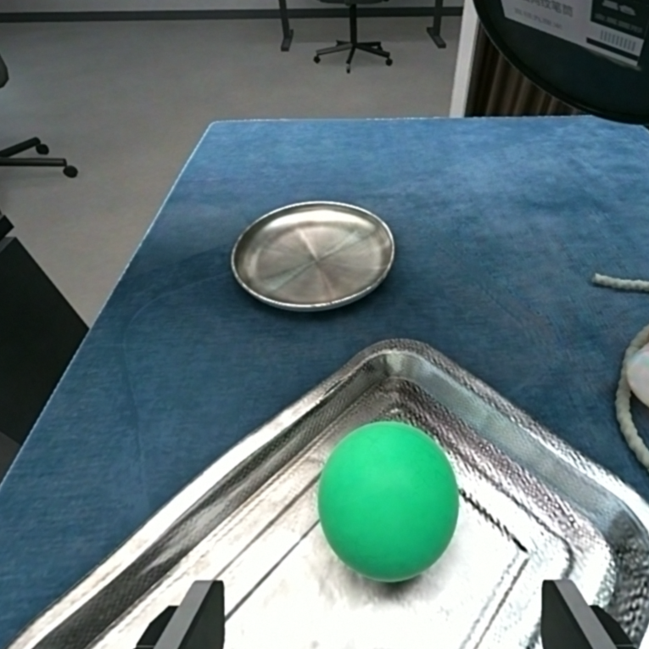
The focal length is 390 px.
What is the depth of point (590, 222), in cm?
38.4
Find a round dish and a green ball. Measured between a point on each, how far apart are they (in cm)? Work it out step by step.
Round dish: pixel (305, 257), depth ≈ 34.5 cm
Green ball: pixel (383, 485), depth ≈ 15.3 cm
Offset across the image ≈ 12.3 cm
Depth offset = 34.5 - 15.3 = 19.2 cm
Total distance = √(offset across the image² + depth offset²) = √(12.3² + 19.2²) = 22.8 cm
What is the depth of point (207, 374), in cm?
26.2
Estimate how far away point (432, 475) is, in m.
0.160
